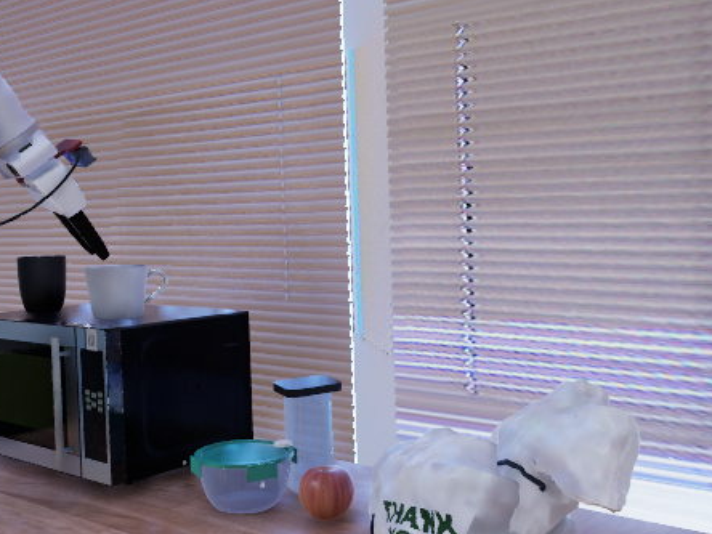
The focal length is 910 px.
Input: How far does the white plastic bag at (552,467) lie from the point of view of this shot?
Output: 0.85 m
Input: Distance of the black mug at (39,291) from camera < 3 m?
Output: Yep
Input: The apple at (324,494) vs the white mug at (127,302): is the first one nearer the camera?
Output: Yep
